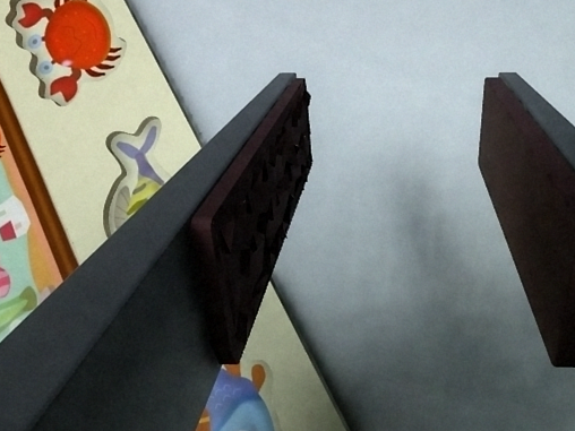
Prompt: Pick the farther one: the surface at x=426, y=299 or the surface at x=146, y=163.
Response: the surface at x=146, y=163

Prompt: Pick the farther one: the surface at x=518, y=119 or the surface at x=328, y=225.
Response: the surface at x=328, y=225

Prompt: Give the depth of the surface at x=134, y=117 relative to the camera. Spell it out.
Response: one hundred ninety-two millimetres

